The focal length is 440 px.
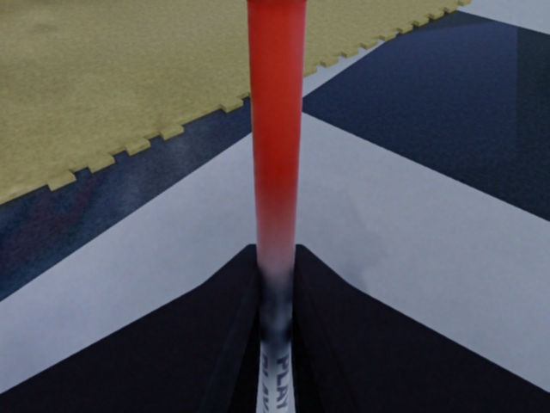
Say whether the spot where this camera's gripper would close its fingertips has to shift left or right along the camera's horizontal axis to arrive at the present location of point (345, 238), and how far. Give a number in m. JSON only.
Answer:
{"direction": "right", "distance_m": 0.117}

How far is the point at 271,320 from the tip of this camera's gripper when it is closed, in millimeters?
17

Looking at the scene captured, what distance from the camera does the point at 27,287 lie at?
2.194 feet

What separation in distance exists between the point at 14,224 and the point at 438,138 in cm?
83.2

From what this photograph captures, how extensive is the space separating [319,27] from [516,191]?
763 millimetres

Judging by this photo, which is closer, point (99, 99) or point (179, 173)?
point (179, 173)

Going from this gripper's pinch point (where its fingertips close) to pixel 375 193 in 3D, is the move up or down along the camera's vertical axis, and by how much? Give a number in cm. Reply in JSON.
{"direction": "up", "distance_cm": 3.9}

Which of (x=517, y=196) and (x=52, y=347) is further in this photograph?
(x=517, y=196)

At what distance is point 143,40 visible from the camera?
1242 millimetres

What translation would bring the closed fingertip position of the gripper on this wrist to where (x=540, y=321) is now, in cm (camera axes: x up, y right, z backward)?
(-14.9, 37.8, -52.7)

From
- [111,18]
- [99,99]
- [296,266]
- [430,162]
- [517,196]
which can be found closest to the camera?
[296,266]

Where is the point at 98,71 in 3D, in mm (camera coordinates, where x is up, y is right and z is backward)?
(338, -443, -1115)

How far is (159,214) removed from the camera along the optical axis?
0.779m

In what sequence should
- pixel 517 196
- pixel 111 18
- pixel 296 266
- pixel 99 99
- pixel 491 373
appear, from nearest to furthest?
pixel 491 373
pixel 296 266
pixel 517 196
pixel 99 99
pixel 111 18

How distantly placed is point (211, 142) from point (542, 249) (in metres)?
0.639

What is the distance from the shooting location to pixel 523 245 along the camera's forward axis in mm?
732

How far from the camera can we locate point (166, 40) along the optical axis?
4.076 ft

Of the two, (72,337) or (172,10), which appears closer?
(72,337)

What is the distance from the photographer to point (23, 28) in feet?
4.251

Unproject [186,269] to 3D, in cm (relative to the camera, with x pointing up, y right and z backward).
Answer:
(-9.9, -13.8, -69.4)

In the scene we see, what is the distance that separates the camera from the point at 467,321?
2.071 ft

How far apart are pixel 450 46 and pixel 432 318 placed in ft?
2.982

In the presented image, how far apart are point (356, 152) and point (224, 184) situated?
10.96 inches

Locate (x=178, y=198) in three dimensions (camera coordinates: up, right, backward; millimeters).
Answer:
(15, -176, -809)

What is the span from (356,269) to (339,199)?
0.160 m

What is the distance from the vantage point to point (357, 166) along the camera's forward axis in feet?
2.871

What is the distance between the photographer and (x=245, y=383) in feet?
0.272
